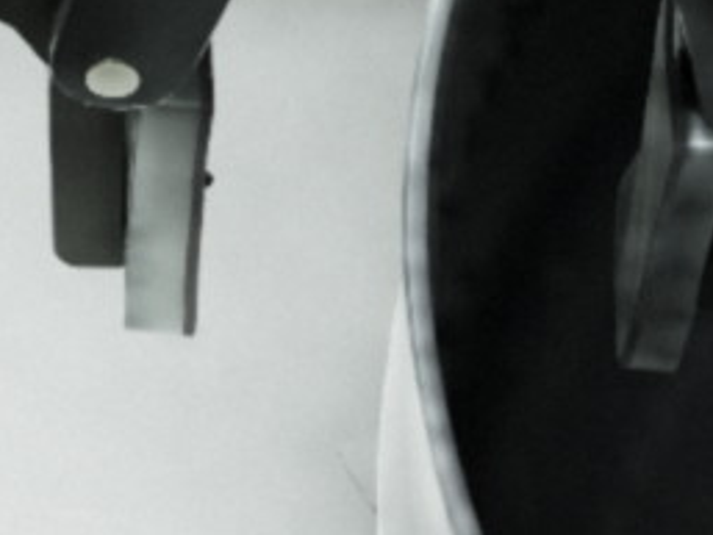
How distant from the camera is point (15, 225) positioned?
496mm

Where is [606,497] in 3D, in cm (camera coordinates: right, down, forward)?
(2.8, 2.6, 46.6)

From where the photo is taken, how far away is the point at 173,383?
19.10 inches

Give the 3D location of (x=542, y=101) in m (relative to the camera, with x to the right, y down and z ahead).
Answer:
(0.020, -0.018, 0.450)

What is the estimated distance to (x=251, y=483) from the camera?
1.569 ft

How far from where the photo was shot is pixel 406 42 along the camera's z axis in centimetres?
51.6

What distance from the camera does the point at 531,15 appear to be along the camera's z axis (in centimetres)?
43.1

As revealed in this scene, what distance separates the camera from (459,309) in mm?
449

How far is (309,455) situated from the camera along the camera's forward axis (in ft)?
1.578

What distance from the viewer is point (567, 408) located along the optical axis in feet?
1.536

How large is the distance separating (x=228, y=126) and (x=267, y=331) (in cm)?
3.0

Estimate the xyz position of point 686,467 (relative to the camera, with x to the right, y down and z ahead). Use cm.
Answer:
(3.8, 2.3, 47.0)

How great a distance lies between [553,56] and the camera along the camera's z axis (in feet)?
1.467
